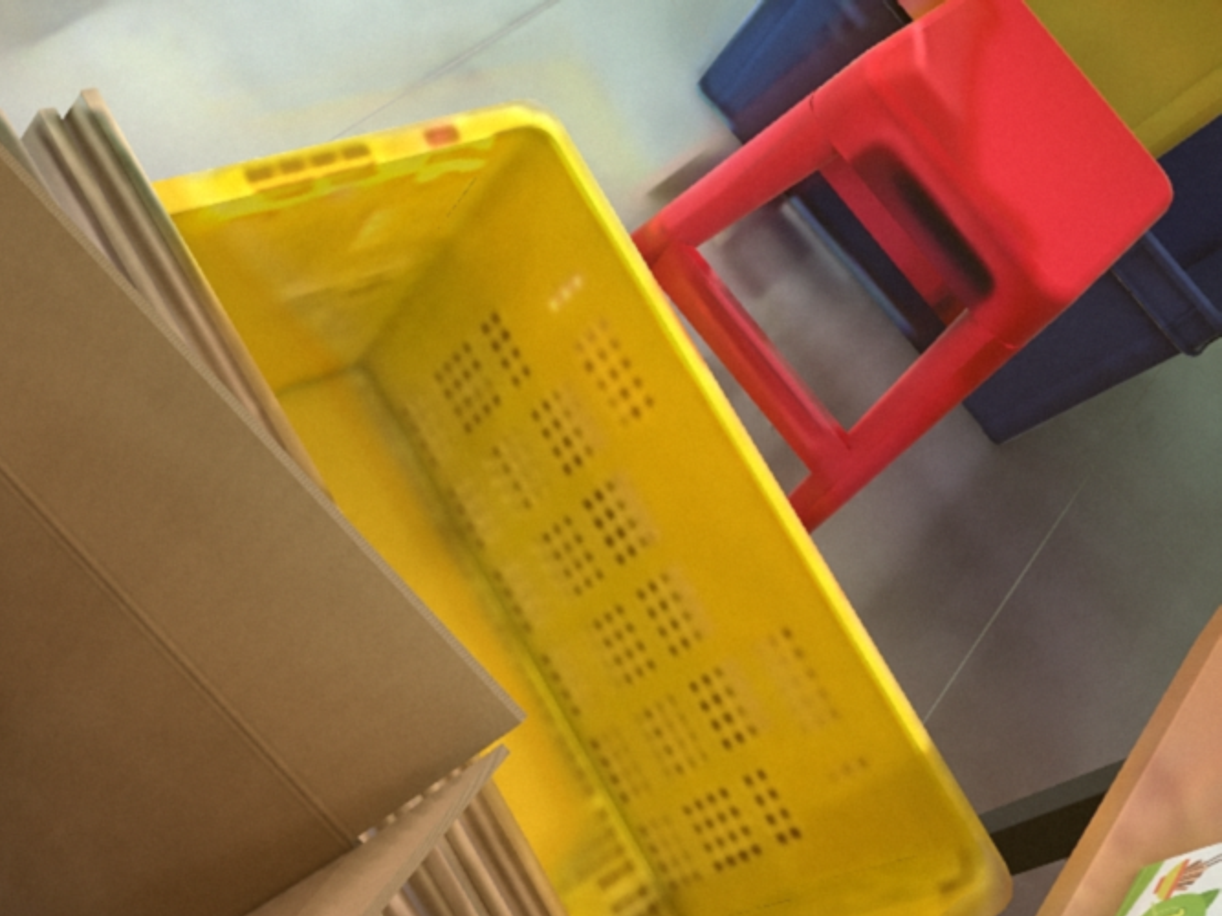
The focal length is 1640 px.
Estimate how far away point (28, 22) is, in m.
1.436
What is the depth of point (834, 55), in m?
1.707
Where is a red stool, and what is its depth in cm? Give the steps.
Position in the image: (1037, 182)
Endpoints: (731, 375), (1093, 85)
Apparent size = sqrt((1093 - 731)^2 + (375 - 85)^2) = 464 px
True size ≈ 38.4 cm
Distance from the camera = focal length * true size / apparent size = 1640 * 38.4 / 464 = 135.7 cm
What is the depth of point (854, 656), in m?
1.018
